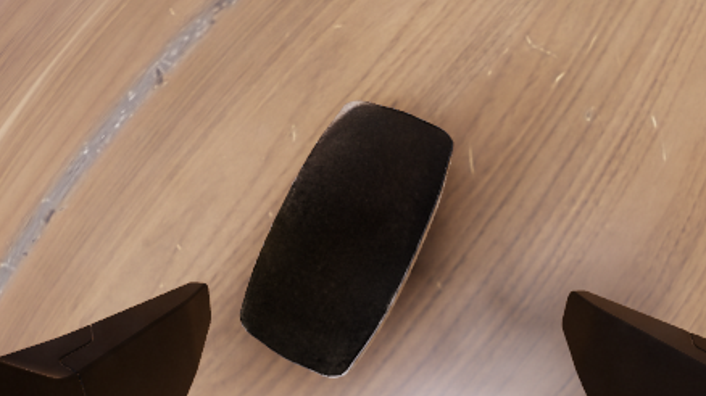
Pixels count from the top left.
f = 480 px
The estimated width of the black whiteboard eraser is 6.0 cm.
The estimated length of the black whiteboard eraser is 11.3 cm.
